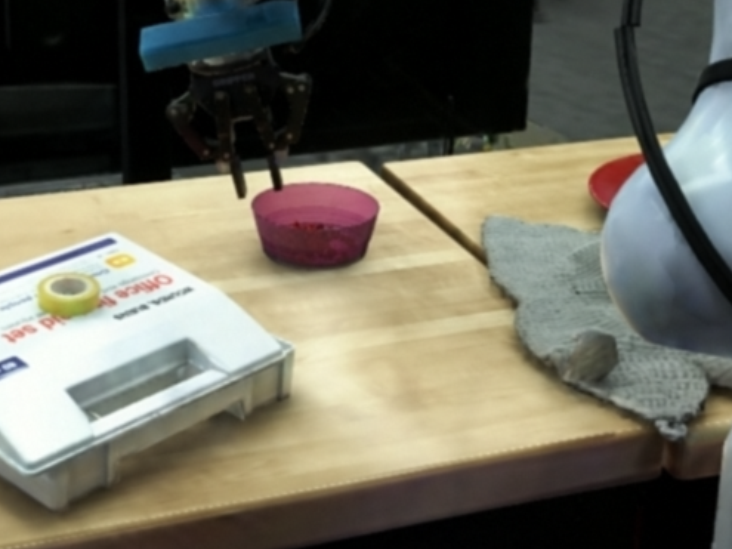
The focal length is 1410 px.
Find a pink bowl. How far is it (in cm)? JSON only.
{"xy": [314, 252], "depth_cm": 125.9}
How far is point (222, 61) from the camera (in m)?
1.230
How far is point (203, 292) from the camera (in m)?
1.056
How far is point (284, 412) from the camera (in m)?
1.033
